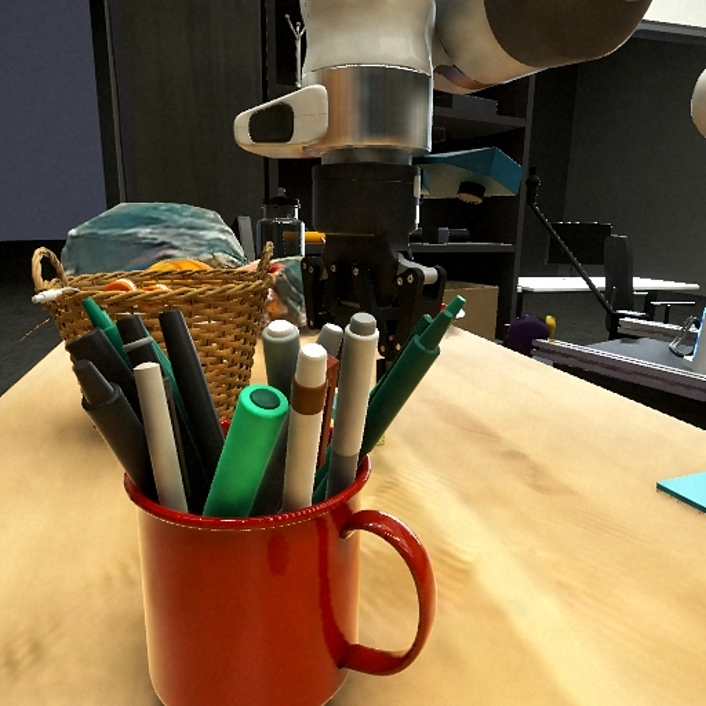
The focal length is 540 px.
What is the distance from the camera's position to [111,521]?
0.300 metres

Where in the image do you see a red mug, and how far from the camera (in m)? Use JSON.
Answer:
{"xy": [224, 600], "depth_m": 0.162}

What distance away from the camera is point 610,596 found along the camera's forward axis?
24.8cm

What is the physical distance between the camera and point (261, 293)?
41.4 centimetres

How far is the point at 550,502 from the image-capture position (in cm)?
33.1

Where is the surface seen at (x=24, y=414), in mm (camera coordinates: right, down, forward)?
(-281, 52, 459)

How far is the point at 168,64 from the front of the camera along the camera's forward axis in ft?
4.216

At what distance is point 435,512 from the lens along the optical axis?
0.317 meters

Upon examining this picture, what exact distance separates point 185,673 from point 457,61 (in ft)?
1.239

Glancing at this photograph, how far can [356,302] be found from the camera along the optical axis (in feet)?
1.273

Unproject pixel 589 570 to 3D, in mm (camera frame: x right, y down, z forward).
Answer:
(117, 108, 267)

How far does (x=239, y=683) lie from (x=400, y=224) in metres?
0.275

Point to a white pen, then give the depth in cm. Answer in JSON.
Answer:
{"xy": [153, 385], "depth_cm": 15.8}

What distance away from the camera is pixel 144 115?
128.7 centimetres

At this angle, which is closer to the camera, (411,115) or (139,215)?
(411,115)

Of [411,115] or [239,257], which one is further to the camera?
[239,257]

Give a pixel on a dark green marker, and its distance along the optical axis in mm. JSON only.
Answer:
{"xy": [425, 342], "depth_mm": 159}

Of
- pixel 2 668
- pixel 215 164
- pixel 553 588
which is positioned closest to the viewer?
pixel 2 668

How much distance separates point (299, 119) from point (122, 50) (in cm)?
116.8

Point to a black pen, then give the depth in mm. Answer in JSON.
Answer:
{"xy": [117, 408], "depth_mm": 149}

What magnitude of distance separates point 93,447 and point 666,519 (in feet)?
1.264
